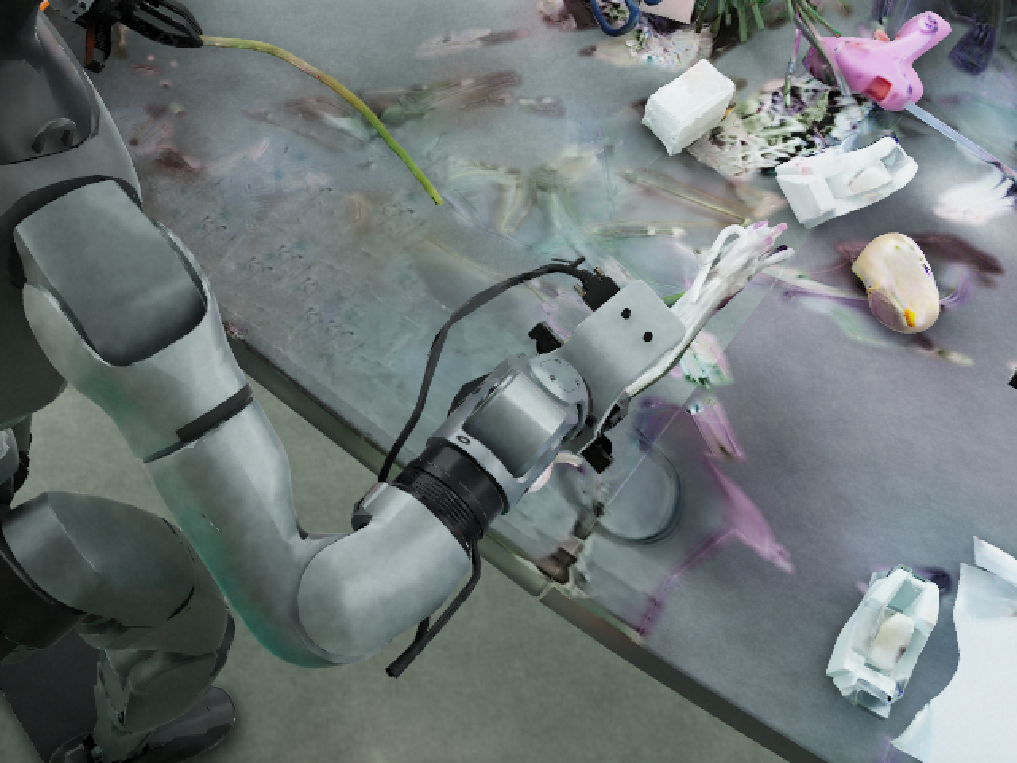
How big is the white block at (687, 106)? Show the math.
Actual size ≈ 7.2 cm
Edge pixels: (654, 134), (725, 76)
Size in the image = sqrt((725 - 654)^2 + (134 - 76)^2) = 92 px
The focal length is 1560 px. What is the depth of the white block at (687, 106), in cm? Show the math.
Depth = focal length * actual size / size in the image = 1560 * 7.2 / 92 = 122.1 cm
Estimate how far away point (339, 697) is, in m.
1.77
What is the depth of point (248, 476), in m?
0.77
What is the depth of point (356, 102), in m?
1.19
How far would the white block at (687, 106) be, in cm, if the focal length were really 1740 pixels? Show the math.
Depth = focal length * actual size / size in the image = 1740 * 7.2 / 92 = 136.2 cm
